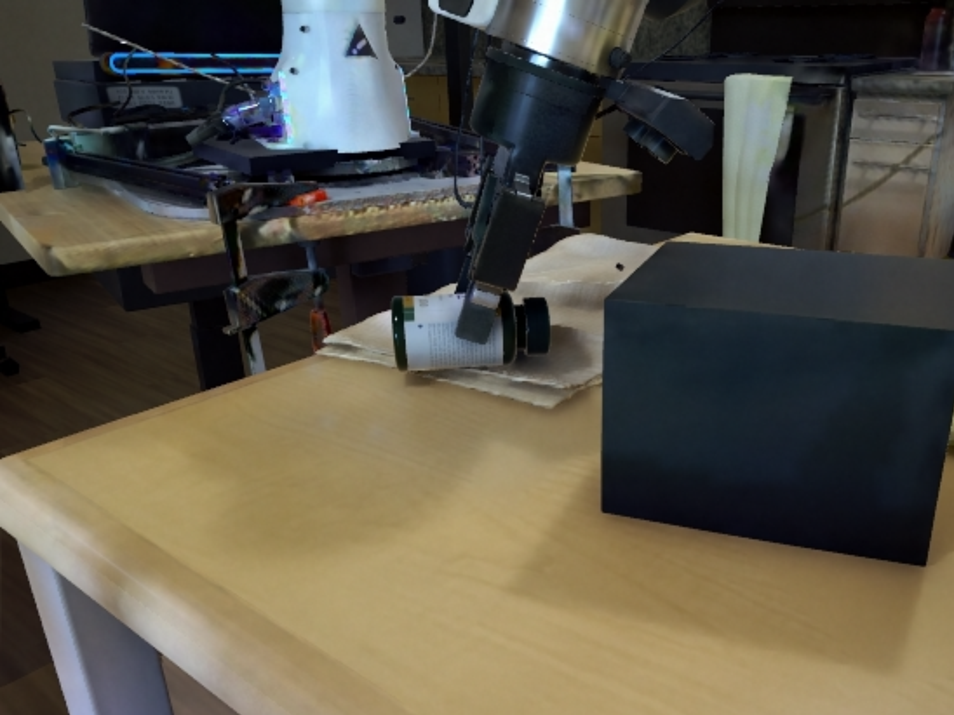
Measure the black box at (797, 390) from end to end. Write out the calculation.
Real size ≈ 15.0 cm
Opposite edges: (602, 360), (953, 415)
Size in the image = √((953 − 602)² + (415 − 360)²) = 355 px
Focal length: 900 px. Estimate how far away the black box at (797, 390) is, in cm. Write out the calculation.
Distance = focal length × real size ÷ size in the image = 900 × 15.0 ÷ 355 = 38.0 cm
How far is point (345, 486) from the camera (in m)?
0.474
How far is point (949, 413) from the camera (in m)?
0.368
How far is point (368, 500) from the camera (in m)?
0.460
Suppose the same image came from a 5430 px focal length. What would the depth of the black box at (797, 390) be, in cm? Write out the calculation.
Distance = focal length × real size ÷ size in the image = 5430 × 15.0 ÷ 355 = 229.4 cm
